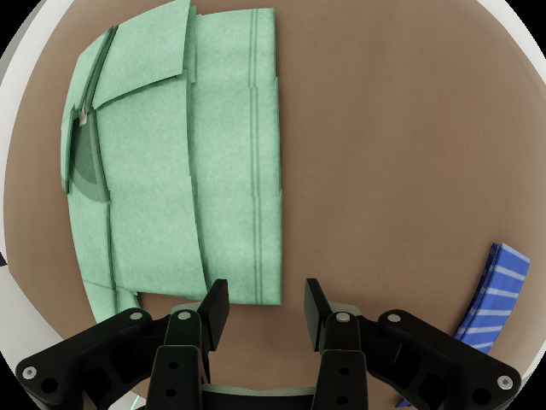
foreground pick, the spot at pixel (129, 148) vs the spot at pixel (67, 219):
The spot at pixel (129, 148).
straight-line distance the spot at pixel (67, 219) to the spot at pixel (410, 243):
34 centimeters.
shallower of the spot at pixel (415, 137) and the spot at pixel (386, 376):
The spot at pixel (386, 376).
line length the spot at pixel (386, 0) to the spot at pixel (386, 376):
31 centimeters.
